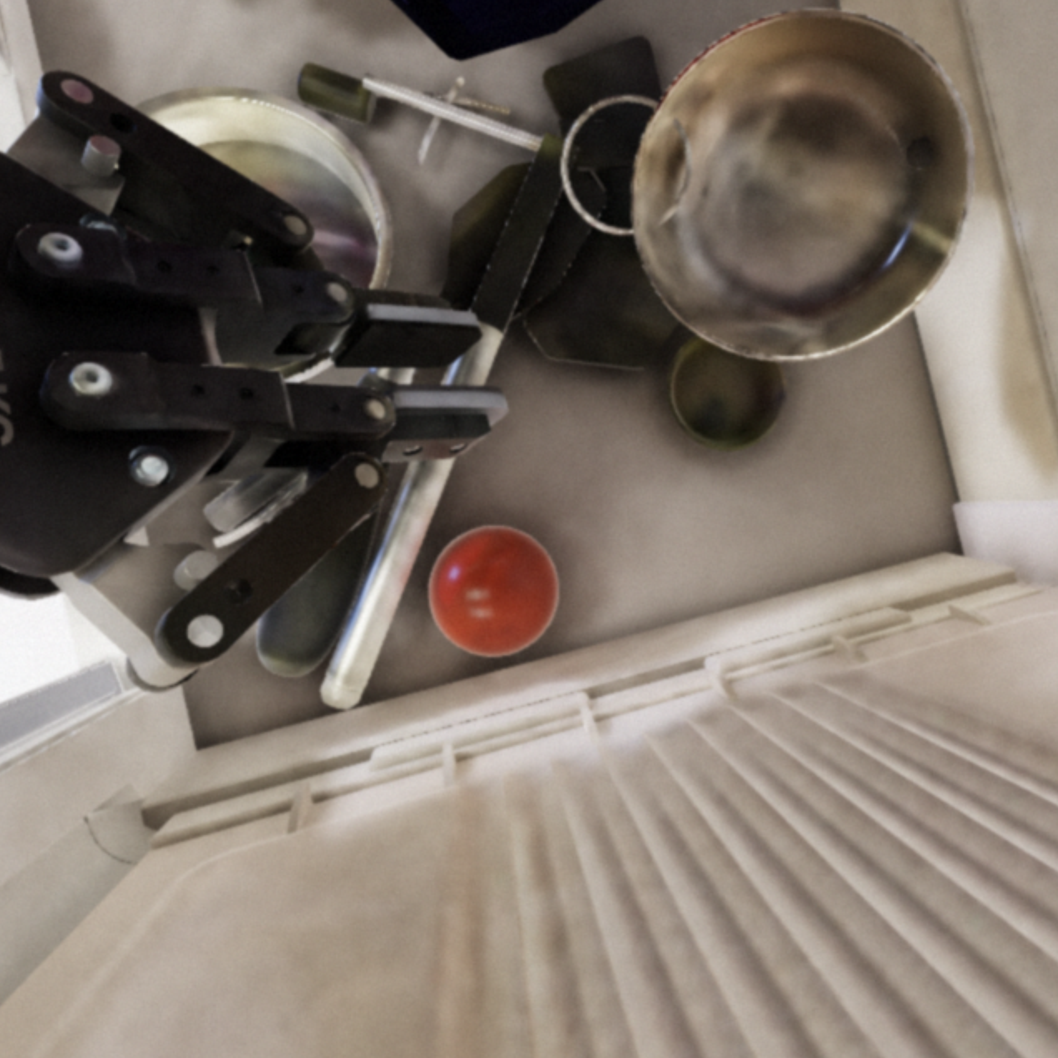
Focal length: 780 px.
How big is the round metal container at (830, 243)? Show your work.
Real size ≈ 8.5 cm
Edges: (710, 45), (866, 342)
Size in pixels = √((866 - 710)² + (342 - 45)²) = 335 px
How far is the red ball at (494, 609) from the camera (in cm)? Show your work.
Real size ≈ 3.9 cm
Edges: (494, 526), (494, 656)
Size in pixels = 656 - 526 = 130 px
Distance from the camera = focal length · real size / size in pixels = 780 · 3.9 / 130 = 23.4 cm
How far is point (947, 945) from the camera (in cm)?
9.4
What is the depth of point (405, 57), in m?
0.264
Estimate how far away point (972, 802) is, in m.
0.125
